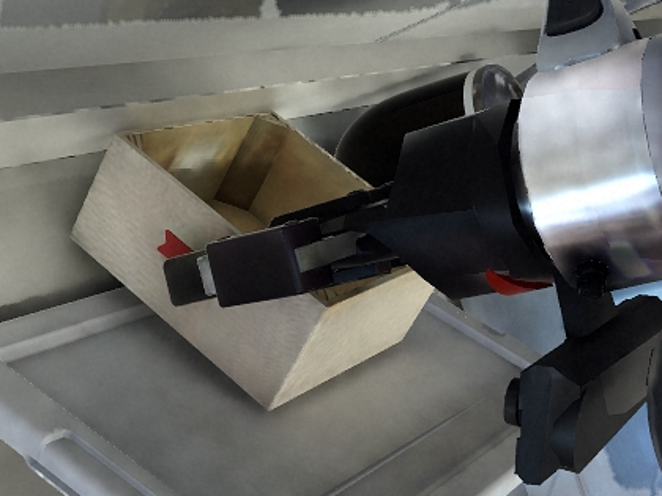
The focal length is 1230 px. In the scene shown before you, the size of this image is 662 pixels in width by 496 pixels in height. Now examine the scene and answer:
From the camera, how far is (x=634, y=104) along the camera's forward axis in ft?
1.36

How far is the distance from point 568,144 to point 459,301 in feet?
1.61

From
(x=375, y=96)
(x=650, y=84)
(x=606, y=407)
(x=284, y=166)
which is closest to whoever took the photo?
(x=650, y=84)

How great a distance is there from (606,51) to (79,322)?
0.27 m

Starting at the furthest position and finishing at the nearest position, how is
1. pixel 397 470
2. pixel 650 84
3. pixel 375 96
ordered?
pixel 375 96, pixel 397 470, pixel 650 84

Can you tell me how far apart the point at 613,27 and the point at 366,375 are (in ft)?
0.80

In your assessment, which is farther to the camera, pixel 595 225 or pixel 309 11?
pixel 309 11

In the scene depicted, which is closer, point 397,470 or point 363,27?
point 397,470

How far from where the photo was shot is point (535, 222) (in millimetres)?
434

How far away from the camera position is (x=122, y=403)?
0.52 m

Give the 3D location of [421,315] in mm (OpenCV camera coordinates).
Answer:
(53, 39, 716)

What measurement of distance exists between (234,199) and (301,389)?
0.516 ft

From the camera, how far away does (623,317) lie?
49.4 cm

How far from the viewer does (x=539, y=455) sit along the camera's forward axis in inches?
16.90

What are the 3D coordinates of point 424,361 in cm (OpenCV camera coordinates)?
(5.1, 6.1, 66.4)

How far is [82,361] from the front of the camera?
0.54 meters

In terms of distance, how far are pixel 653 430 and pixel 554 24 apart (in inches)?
7.25

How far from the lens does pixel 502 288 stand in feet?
1.54

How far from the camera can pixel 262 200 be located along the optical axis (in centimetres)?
69.5

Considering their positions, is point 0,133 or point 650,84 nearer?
point 650,84

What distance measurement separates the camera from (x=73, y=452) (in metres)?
0.48

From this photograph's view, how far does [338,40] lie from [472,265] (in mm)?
212

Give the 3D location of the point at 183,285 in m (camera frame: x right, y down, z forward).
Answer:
(-0.065, 0.017, 0.538)
